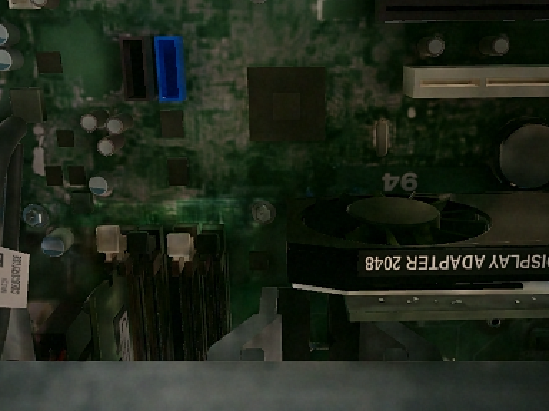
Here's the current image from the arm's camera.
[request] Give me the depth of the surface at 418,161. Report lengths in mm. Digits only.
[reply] 177
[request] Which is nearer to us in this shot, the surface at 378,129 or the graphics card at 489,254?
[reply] graphics card at 489,254
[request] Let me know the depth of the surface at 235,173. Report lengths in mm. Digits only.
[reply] 180
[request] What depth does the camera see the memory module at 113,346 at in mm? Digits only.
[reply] 168
